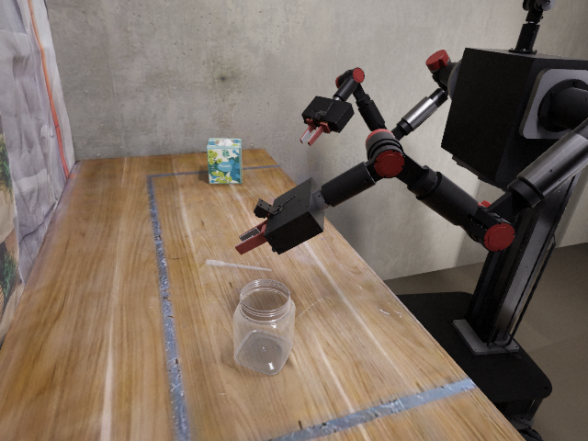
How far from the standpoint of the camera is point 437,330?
1514 mm

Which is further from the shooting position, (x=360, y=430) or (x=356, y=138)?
(x=356, y=138)

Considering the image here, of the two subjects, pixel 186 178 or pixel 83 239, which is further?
pixel 186 178

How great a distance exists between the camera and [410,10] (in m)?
1.603

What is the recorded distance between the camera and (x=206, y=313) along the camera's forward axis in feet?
2.415

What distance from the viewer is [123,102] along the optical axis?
55.06 inches

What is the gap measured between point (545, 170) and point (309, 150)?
114.7cm

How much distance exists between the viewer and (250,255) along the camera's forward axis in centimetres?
92.0

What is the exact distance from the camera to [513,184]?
0.717 m

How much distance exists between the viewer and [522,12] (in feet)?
5.859

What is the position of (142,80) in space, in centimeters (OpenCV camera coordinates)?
(-55.9, -51.9, 138.7)

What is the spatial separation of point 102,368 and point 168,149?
3.536 feet

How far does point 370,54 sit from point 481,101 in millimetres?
754

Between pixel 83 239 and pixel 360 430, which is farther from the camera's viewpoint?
pixel 83 239

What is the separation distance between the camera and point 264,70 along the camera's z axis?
4.966 feet

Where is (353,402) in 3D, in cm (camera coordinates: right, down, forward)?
(9.2, 28.3, 58.2)

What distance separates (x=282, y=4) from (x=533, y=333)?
1990mm
